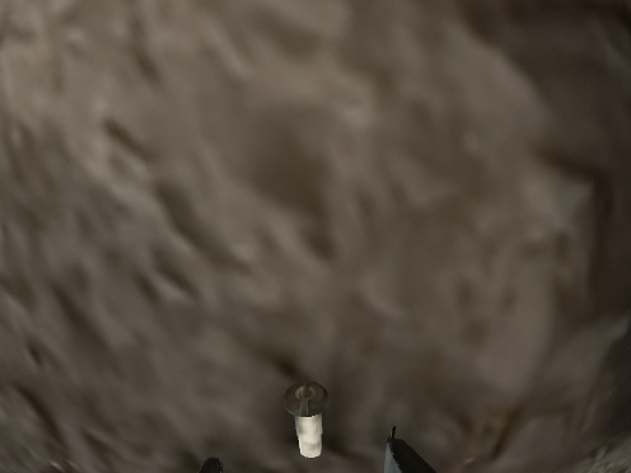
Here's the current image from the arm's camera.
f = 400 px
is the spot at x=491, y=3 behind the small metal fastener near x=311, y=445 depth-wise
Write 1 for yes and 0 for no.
0
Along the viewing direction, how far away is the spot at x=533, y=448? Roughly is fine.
4 in
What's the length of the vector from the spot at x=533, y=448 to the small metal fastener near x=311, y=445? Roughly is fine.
3 in
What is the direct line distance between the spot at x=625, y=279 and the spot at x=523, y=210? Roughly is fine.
2 in
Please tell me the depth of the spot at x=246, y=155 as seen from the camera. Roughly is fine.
3 in
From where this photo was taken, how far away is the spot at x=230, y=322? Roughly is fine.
3 in
